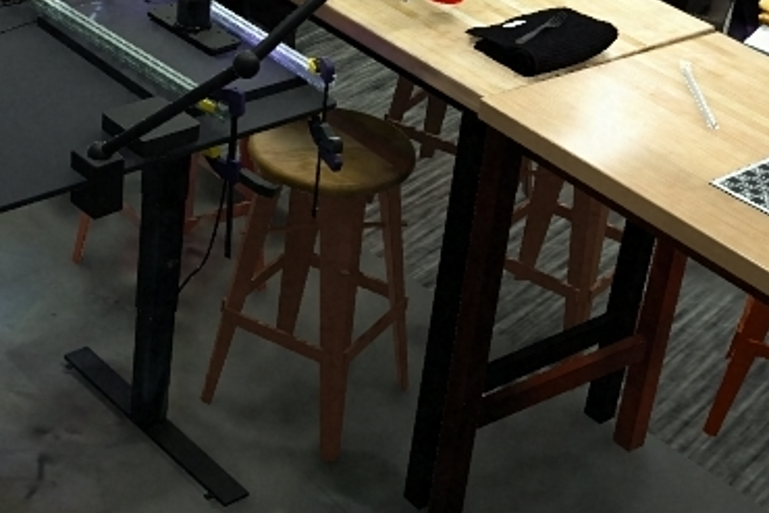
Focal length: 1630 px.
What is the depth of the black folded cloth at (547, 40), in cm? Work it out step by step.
Actual size ≈ 23.4 cm
Opposite edges: (486, 56), (610, 25)
Size in the image = √((610 - 486)² + (56 - 25)²) = 128 px
Depth = focal length × actual size / size in the image = 1630 × 23.4 / 128 = 298.0 cm
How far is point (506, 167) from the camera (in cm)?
279.1
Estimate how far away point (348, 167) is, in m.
3.188
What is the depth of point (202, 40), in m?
2.950
